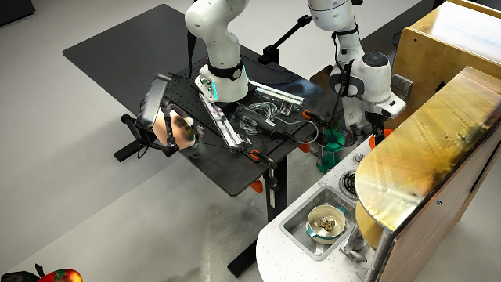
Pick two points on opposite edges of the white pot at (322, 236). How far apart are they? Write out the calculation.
Actual size: about 13.4 cm
Edges: (324, 244), (327, 205)
Size in pixels = sqrt((327 - 324)^2 + (244 - 205)^2) = 39 px
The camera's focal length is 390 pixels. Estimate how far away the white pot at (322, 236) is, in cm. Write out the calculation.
Depth = focal length * actual size / size in pixels = 390 * 13.4 / 39 = 134.0 cm
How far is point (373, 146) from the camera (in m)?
1.461
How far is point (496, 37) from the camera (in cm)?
120.0
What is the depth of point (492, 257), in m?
1.765
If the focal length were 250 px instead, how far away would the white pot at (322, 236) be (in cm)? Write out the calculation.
Depth = focal length * actual size / size in pixels = 250 * 13.4 / 39 = 85.9 cm
